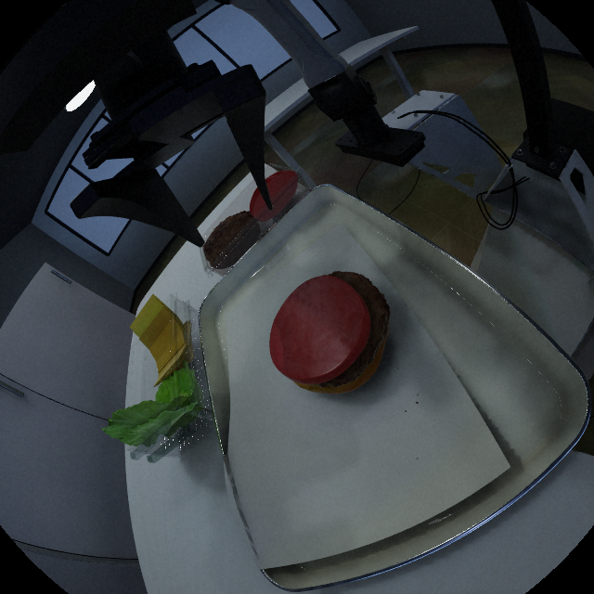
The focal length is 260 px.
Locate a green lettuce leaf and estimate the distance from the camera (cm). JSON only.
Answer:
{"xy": [132, 436], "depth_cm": 20.8}

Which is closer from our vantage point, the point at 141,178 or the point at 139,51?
the point at 139,51

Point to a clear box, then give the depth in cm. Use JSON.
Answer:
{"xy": [192, 437], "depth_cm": 24.8}

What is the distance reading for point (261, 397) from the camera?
236 millimetres

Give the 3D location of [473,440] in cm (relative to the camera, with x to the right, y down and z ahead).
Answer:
(10.2, 8.3, 10.8)

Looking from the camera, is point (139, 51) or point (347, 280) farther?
point (347, 280)

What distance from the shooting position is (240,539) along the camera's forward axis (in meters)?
0.17

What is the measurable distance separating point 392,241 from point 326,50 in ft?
0.95

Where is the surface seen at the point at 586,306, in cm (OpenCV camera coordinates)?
(55.6, 1.9, 26.9)

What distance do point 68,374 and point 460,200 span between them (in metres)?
1.86

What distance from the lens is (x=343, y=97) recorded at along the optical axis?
0.963 ft

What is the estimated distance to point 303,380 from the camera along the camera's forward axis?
16.7 cm

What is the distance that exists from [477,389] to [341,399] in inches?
4.09

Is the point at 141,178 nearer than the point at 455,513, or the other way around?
the point at 455,513

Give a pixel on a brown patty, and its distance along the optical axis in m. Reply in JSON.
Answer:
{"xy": [219, 239], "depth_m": 0.319}

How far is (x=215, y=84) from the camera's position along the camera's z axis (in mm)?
79

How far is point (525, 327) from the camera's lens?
0.11 meters

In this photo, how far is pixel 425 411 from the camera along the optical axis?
14.4cm

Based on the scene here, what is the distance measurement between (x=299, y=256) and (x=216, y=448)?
24.8 cm

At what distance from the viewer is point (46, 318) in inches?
23.55
